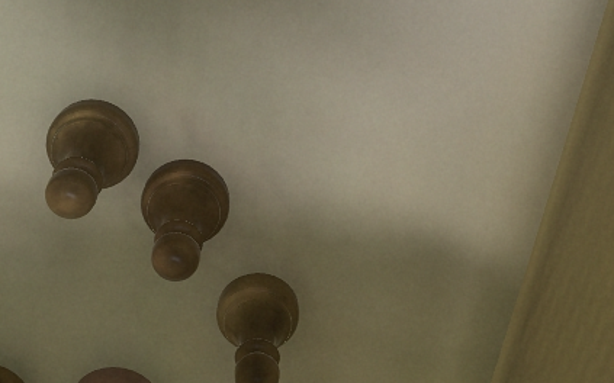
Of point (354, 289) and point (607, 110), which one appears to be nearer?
point (607, 110)

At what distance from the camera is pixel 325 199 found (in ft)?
0.429

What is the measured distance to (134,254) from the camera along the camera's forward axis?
134mm

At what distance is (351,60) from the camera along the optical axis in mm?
121

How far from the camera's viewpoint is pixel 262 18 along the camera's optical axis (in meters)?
0.118

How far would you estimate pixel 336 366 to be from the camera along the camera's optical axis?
0.145 metres

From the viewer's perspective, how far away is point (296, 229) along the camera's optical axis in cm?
13.3

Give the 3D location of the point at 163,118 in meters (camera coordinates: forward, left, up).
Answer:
(0.124, 0.021, 0.011)

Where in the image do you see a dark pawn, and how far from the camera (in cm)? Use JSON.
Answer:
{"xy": [263, 319], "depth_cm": 13.1}

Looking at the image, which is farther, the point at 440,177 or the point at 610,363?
the point at 440,177

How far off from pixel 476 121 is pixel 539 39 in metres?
0.014

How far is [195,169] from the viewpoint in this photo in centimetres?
12.4

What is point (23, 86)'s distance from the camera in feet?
0.398

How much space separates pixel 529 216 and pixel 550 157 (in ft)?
0.034

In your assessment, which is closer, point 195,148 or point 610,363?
point 610,363

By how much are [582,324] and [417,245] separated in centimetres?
2.9

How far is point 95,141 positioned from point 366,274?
48 mm

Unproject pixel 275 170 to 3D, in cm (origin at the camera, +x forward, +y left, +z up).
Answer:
(12.8, 0.5, 0.3)
